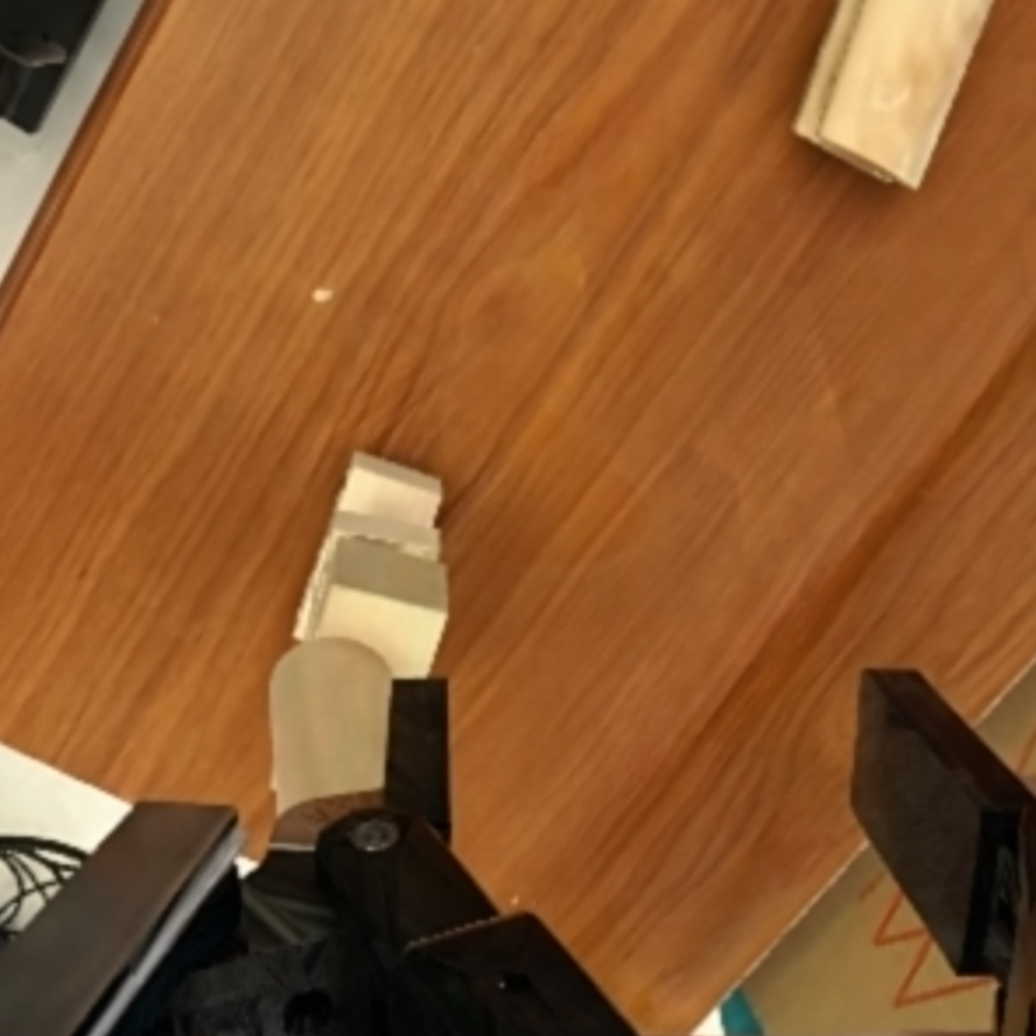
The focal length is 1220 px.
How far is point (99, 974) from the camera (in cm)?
9.2
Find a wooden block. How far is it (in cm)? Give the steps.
Location: (887, 54)
Edges: (826, 35), (958, 88)
Span in pixels = √((958 − 826)² + (88 − 35)²) = 142 px
Actual span ≈ 3.8 cm
Distance from the camera = focal length × actual span ÷ span in pixels = 1220 × 3.8 ÷ 142 = 32.6 cm
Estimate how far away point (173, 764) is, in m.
0.41
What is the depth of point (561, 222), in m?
0.35
